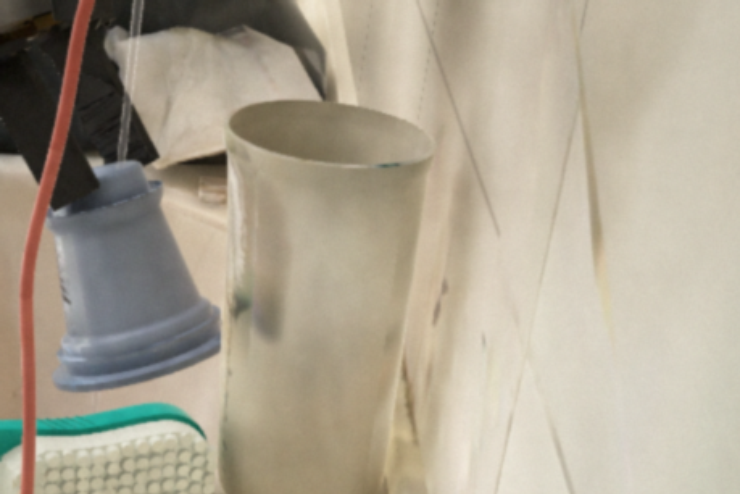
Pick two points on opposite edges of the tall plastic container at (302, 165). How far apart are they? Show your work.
True size ≈ 8.1 cm
Edge pixels: (222, 301), (406, 328)
Size in the image = √((406 − 222)² + (328 − 301)²) = 186 px
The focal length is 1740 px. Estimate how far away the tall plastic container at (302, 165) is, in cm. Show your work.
Distance = focal length × true size ÷ size in the image = 1740 × 8.1 ÷ 186 = 75.8 cm
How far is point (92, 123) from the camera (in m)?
0.951
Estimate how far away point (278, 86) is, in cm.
120.4
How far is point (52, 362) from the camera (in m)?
1.186
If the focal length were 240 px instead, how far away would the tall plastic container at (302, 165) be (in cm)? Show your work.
Distance = focal length × true size ÷ size in the image = 240 × 8.1 ÷ 186 = 10.5 cm
